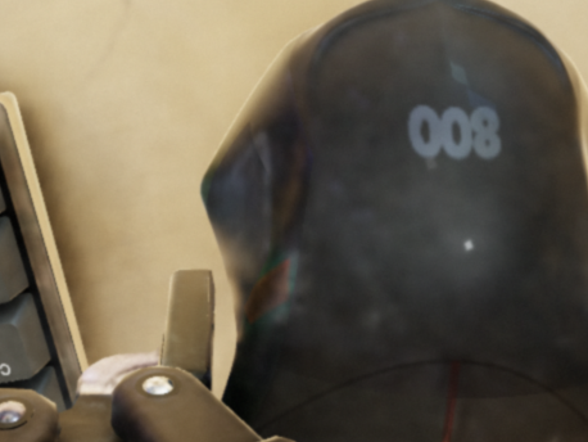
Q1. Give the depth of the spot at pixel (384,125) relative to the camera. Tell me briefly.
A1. Relative to the camera, the spot at pixel (384,125) sits at a depth of 5.1 inches.

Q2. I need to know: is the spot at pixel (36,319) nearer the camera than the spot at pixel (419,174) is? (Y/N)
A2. N

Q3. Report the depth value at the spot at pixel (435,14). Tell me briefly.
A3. The camera sees the spot at pixel (435,14) at a depth of 5.5 inches.

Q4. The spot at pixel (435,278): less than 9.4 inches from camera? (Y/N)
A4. Y

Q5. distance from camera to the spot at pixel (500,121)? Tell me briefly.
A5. The camera is separated from the spot at pixel (500,121) by 5.2 inches.

